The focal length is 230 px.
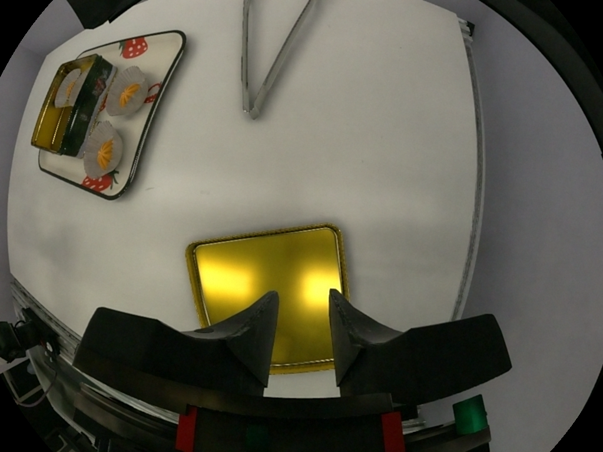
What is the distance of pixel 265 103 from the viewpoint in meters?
0.242

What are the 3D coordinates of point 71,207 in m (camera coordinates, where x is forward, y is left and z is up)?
(0.260, 0.400, 0.032)

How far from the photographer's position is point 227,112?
0.800 feet

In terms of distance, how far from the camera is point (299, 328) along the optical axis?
0.824 ft

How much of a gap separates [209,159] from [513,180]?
0.398 meters

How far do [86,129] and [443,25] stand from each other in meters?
0.601

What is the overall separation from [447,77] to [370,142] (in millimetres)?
170

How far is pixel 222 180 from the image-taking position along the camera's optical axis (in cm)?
24.8

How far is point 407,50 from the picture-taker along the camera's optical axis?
23.0cm

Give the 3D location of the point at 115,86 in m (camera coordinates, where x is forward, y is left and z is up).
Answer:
(0.217, 0.274, 0.205)

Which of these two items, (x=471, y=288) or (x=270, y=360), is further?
(x=471, y=288)

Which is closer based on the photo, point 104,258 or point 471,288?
point 104,258

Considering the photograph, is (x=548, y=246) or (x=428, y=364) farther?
(x=548, y=246)

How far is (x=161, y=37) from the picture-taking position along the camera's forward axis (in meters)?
0.226

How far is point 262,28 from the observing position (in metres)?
0.236

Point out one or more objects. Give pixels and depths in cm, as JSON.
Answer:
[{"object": "rectangular cookie tin", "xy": [74, 132], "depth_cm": 21.1}, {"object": "white paper cup", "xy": [98, 137], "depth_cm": 23.1}]

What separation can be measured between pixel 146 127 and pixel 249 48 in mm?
168

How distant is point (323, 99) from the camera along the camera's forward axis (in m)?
0.239
